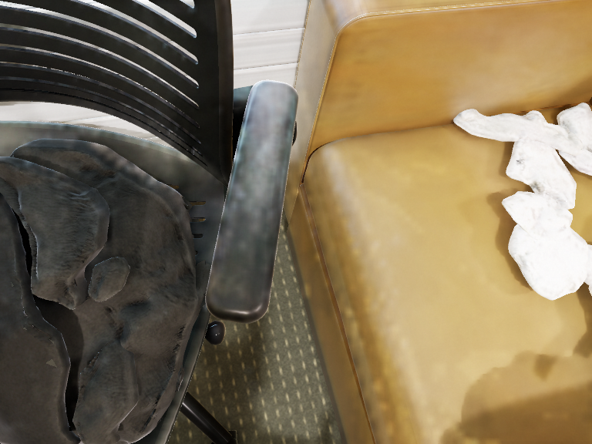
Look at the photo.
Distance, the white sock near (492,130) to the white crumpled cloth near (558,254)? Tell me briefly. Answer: ~227 millimeters
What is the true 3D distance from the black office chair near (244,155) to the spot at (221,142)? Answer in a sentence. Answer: I get 66 millimeters.
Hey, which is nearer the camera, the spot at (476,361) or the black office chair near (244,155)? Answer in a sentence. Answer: The black office chair near (244,155) sits closer.
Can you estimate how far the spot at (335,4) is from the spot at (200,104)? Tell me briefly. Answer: Around 234 millimeters.
